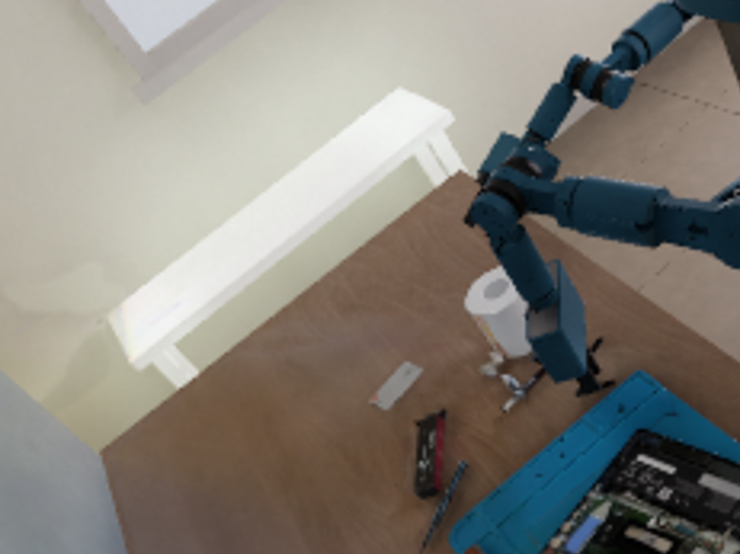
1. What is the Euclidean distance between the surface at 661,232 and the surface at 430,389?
about 1.9 feet
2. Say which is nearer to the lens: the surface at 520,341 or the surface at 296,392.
the surface at 520,341
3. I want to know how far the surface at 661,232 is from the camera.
about 3.5 feet
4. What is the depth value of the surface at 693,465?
about 3.8 feet
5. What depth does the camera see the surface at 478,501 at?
about 4.3 feet
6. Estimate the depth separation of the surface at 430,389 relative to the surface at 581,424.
about 0.8 feet
